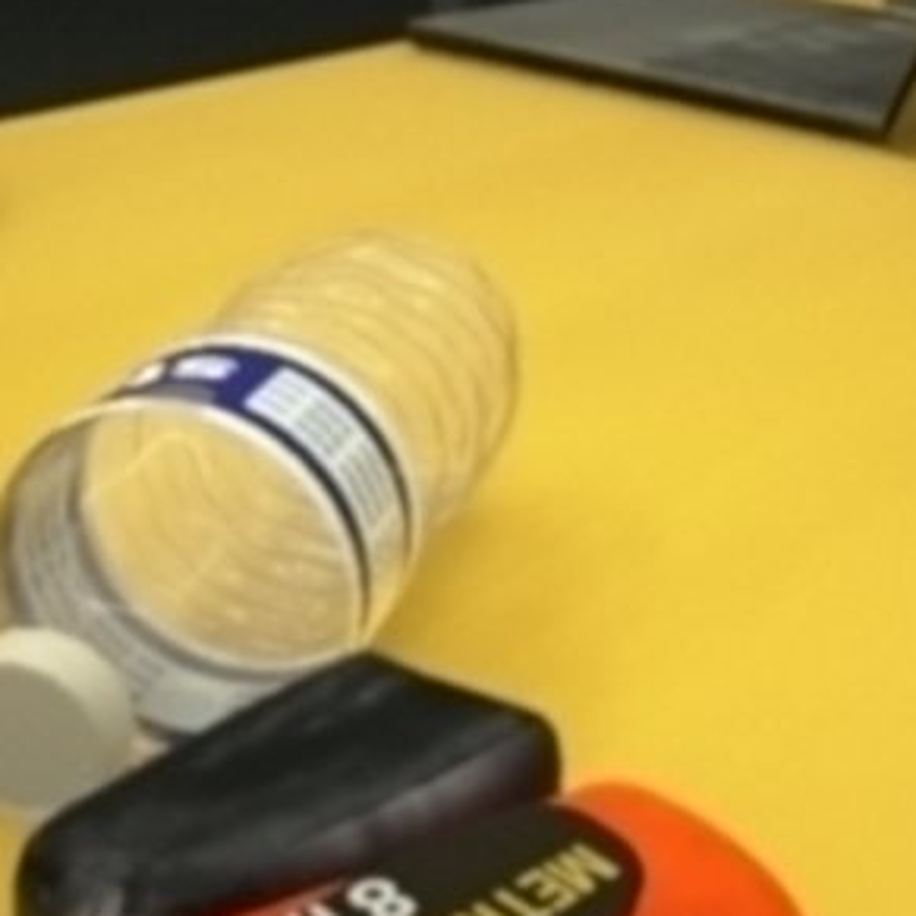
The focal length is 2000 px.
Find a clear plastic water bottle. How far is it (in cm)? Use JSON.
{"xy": [218, 574], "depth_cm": 29.5}
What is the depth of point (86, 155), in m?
0.70
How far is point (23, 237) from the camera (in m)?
0.60
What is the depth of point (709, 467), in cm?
48.7
